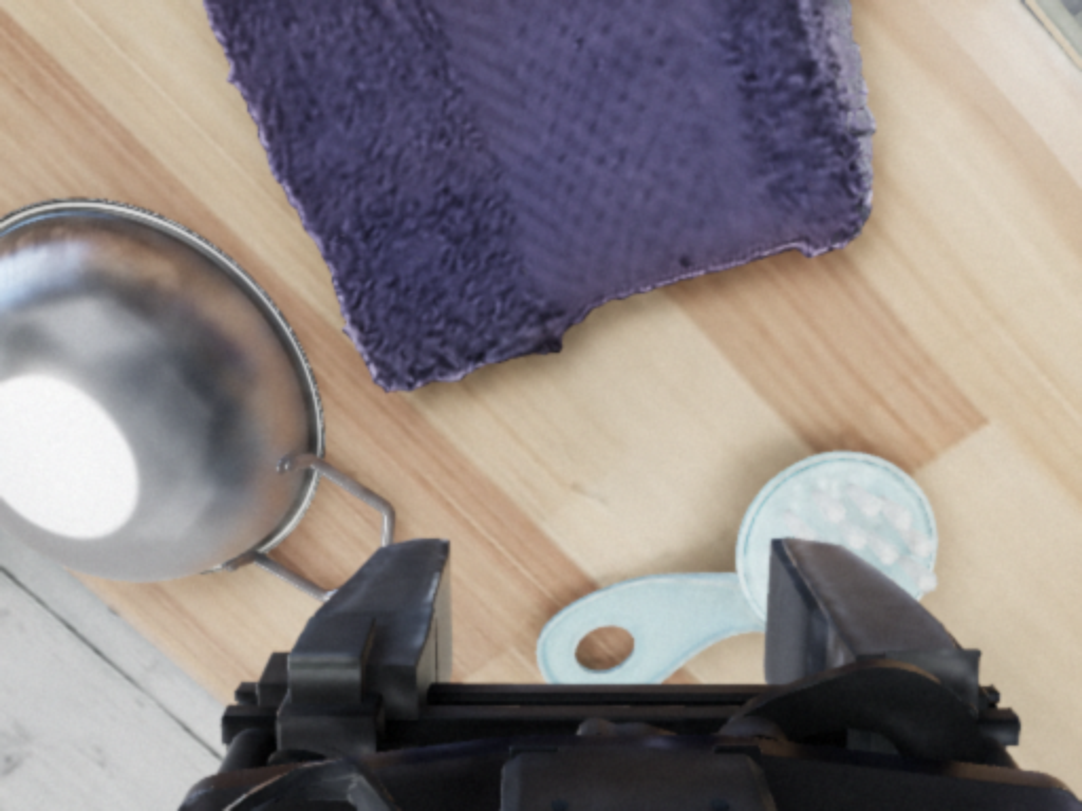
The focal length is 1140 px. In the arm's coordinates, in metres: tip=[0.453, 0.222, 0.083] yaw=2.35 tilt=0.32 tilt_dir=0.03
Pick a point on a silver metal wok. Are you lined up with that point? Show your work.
Silver metal wok: pixel (127, 389)
Going straight down, the gripper lands at: (651, 435)
Error right in the picture: about -0.105 m
Error up in the picture: about 0.013 m
Picture right, in the arm's axes = (cos(yaw), sin(yaw)) = (cos(2.35), sin(2.35)) = (-0.703, 0.711)
Picture up, in the arm's axes = (-sin(yaw), cos(yaw)) = (-0.711, -0.703)
Move = error right * picture right + error up * picture up = -0.105 * (-0.703, 0.711) + 0.013 * (-0.711, -0.703) = (0.065, -0.084) m
New position = tip + move = (0.453, 0.222) + (0.065, -0.084) = (0.518, 0.138) m
Length of the move = sqrt(0.065^2 + (-0.084)^2) = 0.106 m
Lined up (within 0.02 m)? 0.106 >= 0.02, so no
